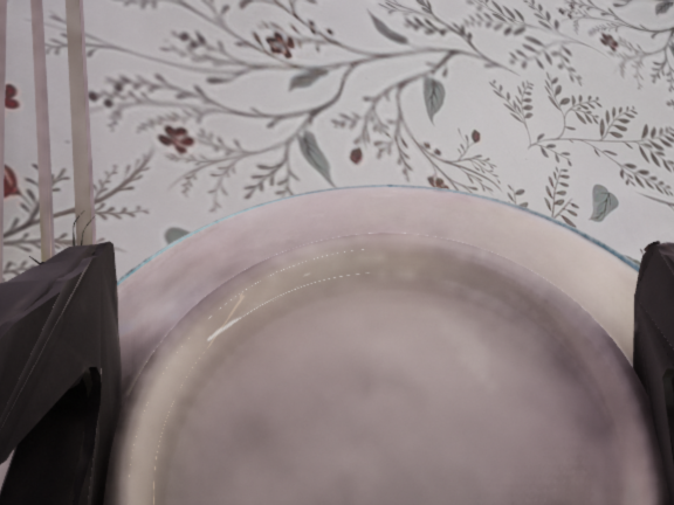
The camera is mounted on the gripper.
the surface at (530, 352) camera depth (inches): 4
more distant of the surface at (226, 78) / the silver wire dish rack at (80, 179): surface at (226, 78)
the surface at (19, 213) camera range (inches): 15
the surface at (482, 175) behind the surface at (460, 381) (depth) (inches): 16
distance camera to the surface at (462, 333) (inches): 4
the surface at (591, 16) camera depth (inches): 25
